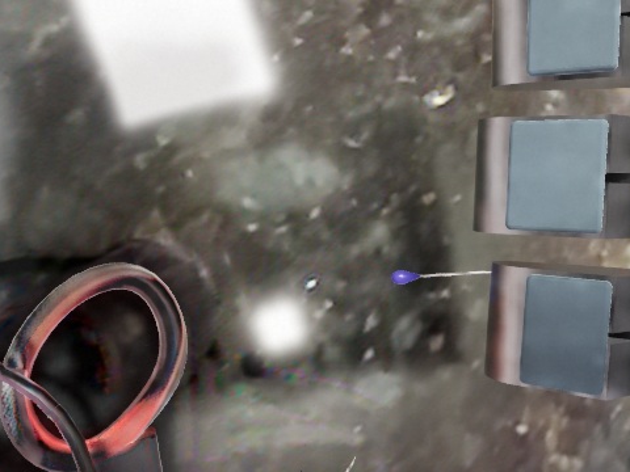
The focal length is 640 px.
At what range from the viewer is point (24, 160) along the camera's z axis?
14.8 centimetres

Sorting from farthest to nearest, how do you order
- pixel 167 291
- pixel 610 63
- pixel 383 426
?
pixel 383 426 → pixel 167 291 → pixel 610 63

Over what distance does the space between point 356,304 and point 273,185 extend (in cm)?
3.8

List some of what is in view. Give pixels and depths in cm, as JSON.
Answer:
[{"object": "thin dark cable", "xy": [17, 383], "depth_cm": 13.0}, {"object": "blue headed pin", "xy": [399, 274], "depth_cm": 16.9}]

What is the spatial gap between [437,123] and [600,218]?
0.213ft

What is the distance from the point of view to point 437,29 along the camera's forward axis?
7.25 inches

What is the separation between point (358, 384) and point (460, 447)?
33 mm

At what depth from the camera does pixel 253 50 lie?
167mm

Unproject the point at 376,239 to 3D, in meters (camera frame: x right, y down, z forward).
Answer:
(0.016, 0.001, 0.172)

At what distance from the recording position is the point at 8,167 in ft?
0.480

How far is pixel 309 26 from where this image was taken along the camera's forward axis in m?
0.173

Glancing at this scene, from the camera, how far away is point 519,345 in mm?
133

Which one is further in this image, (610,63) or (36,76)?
(36,76)

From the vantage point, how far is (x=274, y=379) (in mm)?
160

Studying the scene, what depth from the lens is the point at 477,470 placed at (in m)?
0.174

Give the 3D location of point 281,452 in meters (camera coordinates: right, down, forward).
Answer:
(-0.008, 0.054, 0.159)

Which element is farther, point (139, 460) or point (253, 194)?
point (253, 194)

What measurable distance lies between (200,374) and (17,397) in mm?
41
